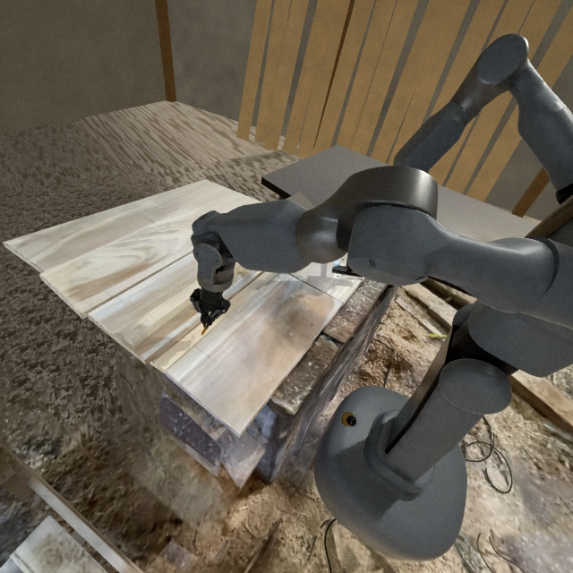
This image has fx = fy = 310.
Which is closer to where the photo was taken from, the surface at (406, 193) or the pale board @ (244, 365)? the surface at (406, 193)
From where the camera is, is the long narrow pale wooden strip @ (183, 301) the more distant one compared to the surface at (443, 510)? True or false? false
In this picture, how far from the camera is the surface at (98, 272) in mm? 952 millimetres
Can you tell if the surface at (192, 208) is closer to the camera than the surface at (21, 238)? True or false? false
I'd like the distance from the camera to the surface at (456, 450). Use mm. 1275 millimetres
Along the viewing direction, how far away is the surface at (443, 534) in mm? 1066 millimetres
